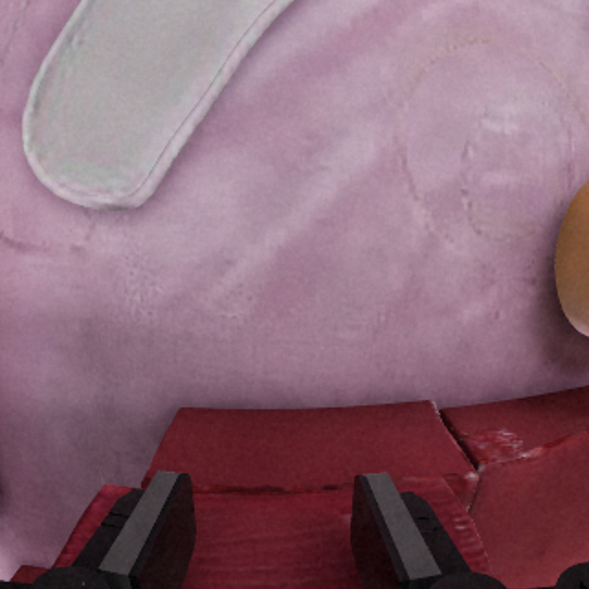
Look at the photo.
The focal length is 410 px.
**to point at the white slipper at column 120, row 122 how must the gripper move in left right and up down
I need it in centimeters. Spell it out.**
left: six centimetres, up: eleven centimetres

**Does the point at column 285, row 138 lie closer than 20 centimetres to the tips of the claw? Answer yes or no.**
yes

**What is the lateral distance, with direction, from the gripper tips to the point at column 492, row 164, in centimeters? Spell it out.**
right: nine centimetres

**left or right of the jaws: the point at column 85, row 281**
left

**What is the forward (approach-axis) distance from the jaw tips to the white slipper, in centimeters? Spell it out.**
eight centimetres

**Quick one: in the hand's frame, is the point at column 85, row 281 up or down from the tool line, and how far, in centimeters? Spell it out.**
up: five centimetres

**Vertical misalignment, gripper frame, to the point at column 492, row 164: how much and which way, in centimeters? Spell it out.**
up: ten centimetres

